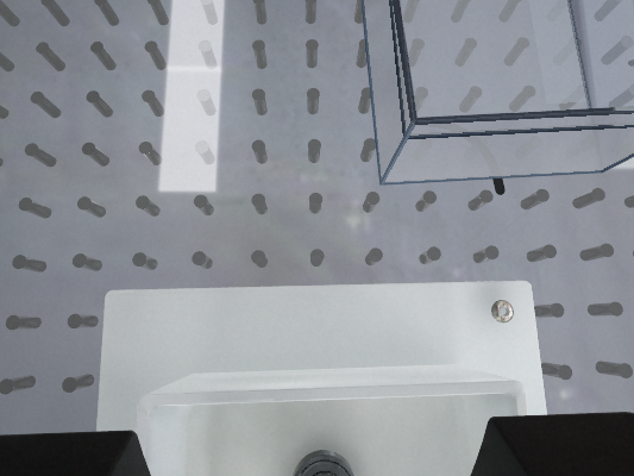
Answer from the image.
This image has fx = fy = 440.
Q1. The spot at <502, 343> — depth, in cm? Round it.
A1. 18 centimeters

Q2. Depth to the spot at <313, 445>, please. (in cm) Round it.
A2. 17 centimeters

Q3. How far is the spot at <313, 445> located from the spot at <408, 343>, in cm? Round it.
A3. 5 centimeters

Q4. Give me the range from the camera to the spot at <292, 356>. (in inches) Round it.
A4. 7 inches

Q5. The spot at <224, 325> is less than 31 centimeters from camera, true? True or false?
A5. True

